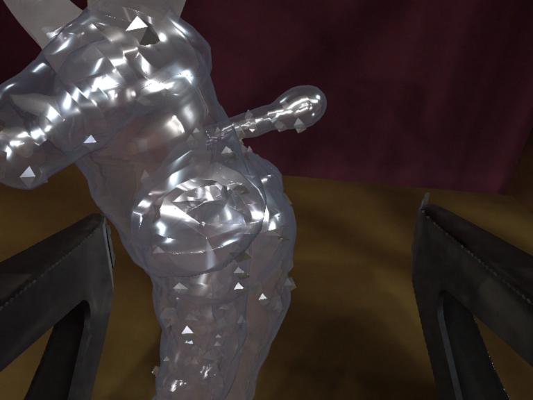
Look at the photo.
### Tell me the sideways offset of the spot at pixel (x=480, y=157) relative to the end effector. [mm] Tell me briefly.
From here, 123 millimeters to the right.

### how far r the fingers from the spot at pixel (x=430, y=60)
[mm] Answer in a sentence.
I'd put it at 214 millimeters.

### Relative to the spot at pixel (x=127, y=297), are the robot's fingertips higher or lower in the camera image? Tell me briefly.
In the camera image, the robot's fingertips appear higher than the spot at pixel (x=127, y=297).

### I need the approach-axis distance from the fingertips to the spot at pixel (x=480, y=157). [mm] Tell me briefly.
Approx. 190 millimeters.

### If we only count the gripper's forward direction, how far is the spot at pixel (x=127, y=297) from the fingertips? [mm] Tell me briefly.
Approx. 40 millimeters.

